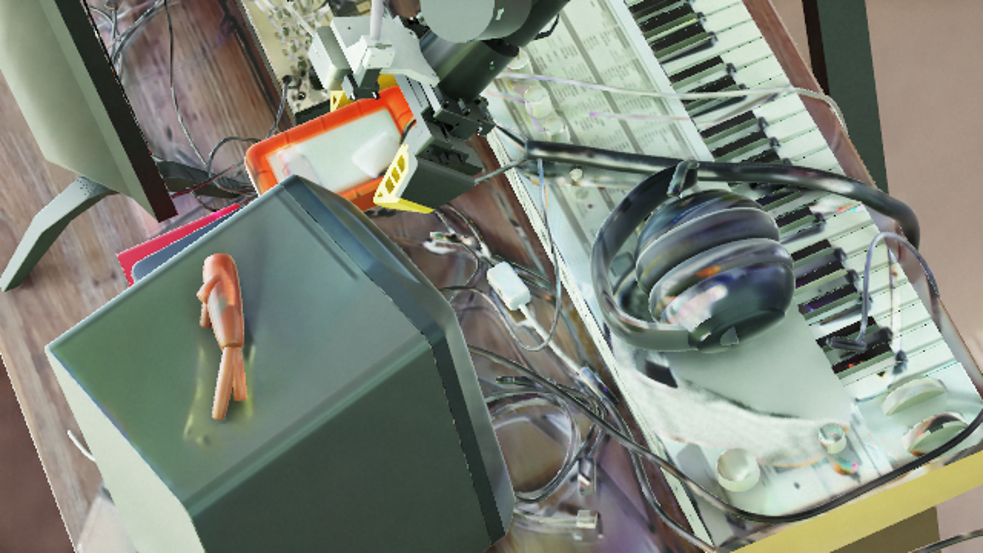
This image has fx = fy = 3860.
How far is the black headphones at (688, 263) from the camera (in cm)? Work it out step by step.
Actual span ≈ 13.8 cm
Opposite edges: (597, 305), (776, 224)
Apparent span = √((776 - 597)² + (305 - 224)²) = 196 px
Depth = focal length · actual span / apparent span = 3860 · 13.8 / 196 = 271.8 cm
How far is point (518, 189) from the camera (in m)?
2.865
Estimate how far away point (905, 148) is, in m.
3.806
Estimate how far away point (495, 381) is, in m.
2.804
